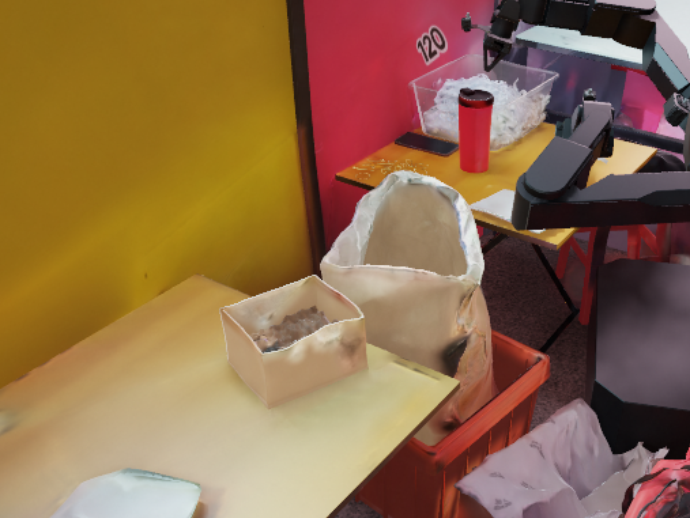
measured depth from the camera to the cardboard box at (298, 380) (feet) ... 4.2
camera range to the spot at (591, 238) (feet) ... 7.1
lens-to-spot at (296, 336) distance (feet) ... 4.4
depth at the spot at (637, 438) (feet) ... 5.6
